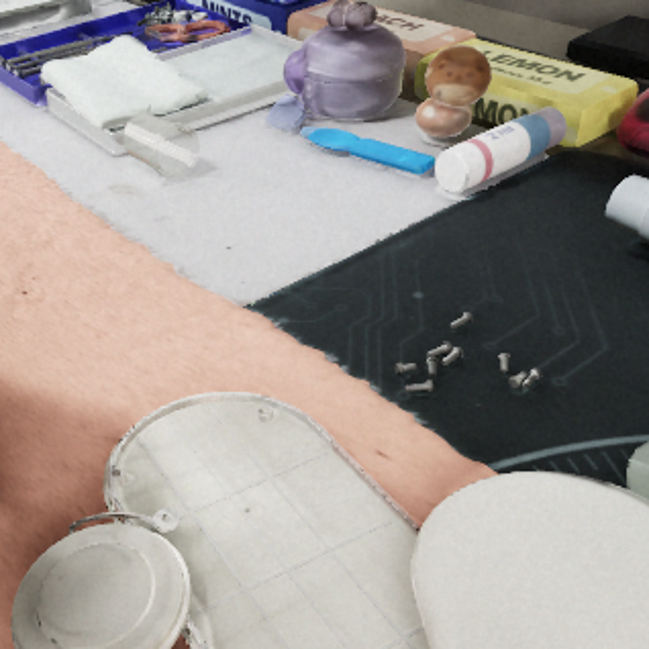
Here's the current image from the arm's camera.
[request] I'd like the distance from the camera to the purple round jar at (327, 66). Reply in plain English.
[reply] 13.9 inches from the camera.
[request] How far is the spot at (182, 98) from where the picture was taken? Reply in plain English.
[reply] Looks like 14.0 inches.
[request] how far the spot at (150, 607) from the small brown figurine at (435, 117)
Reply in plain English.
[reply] roughly 9.5 inches
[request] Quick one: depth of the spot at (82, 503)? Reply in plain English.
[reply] 7.2 inches.
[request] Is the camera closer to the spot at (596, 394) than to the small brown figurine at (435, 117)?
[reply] Yes
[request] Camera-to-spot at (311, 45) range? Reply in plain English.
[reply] I'd estimate 14.2 inches.
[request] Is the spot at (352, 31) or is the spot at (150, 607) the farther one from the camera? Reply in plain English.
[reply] The spot at (352, 31), by depth.
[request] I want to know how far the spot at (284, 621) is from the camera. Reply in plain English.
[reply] Roughly 6.1 inches from the viewpoint.
